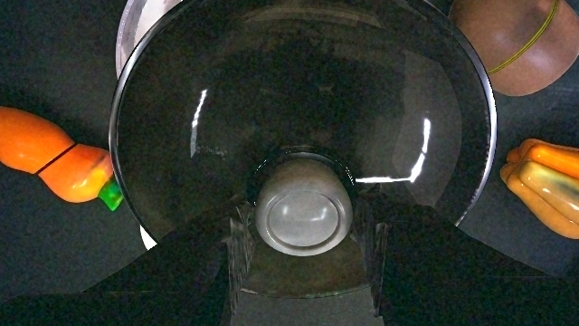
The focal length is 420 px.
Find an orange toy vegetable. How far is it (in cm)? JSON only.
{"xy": [33, 142], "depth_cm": 21.4}
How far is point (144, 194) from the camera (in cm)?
12.8
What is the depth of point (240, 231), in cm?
10.0
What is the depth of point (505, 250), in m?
0.298
